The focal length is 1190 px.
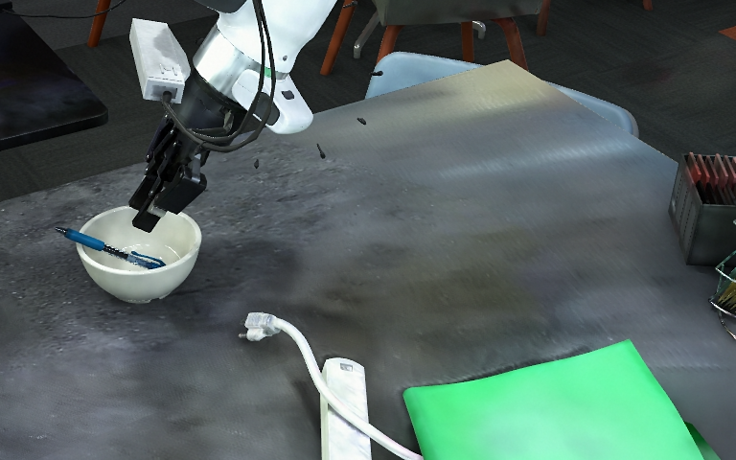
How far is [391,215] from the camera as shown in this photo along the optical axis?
1450 millimetres

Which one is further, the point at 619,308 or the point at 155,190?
the point at 619,308

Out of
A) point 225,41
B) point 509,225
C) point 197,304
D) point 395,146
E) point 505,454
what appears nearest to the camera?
point 505,454

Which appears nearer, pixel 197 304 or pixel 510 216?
pixel 197 304

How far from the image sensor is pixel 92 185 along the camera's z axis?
147.3 cm

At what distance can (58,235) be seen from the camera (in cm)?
138.1

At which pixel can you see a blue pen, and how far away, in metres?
(131, 256), 1.284 metres

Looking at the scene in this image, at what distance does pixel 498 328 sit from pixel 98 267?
42.6 cm

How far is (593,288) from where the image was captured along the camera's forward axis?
134.5 centimetres

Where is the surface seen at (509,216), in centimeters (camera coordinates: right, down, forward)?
(17.3, -1.7, 146.2)

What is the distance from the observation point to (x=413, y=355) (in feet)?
4.047

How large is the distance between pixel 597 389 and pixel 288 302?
1.151 feet

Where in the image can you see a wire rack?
(724, 325)

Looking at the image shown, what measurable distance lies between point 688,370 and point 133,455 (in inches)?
22.38

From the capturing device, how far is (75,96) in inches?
66.19

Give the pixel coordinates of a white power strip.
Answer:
[338,382]

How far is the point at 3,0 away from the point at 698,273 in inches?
45.97

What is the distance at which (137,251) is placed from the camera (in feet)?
4.388

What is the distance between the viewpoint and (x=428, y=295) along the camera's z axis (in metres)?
1.319

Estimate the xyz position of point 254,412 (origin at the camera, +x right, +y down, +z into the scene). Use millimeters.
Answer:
(-110, 176, 1150)
